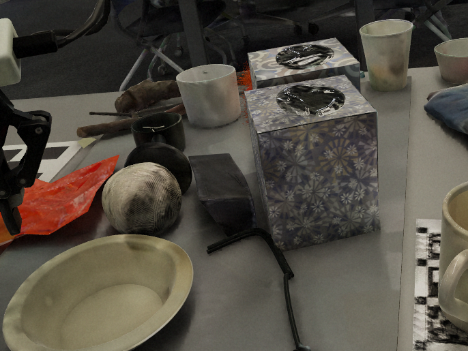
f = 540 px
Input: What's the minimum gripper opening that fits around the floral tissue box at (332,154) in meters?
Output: 0.115m.
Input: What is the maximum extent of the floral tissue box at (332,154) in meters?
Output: 0.164m.
